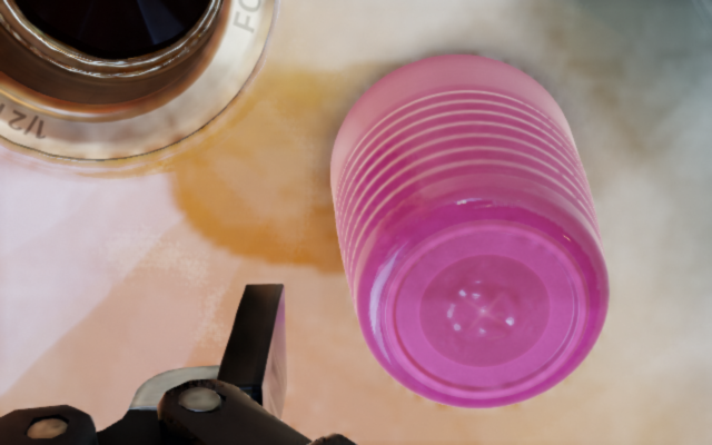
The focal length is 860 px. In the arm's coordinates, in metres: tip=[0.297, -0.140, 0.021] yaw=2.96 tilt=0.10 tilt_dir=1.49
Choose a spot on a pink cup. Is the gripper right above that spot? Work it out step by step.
Pink cup: at (458, 151)
Where the gripper would land: (490, 265)
Offset right in the picture ≈ -0.006 m
Offset up in the picture ≈ 0.019 m
Picture right, in the arm's axes = (cos(yaw), sin(yaw)) = (cos(2.96), sin(2.96)) = (-0.984, 0.181)
Picture up, in the arm's axes = (-sin(yaw), cos(yaw)) = (-0.181, -0.984)
Move = offset right · picture right + offset up · picture up = -0.006 · (-0.984, 0.181) + 0.019 · (-0.181, -0.984) = (0.002, -0.020) m
Target = tip + move = (0.297, -0.140) + (0.002, -0.020) = (0.299, -0.160) m
Length of the move = √(0.002² + (-0.020)²) = 0.02010 m
Lined up (within 0.02 m)? 0.02010 ≥ 0.02, so no
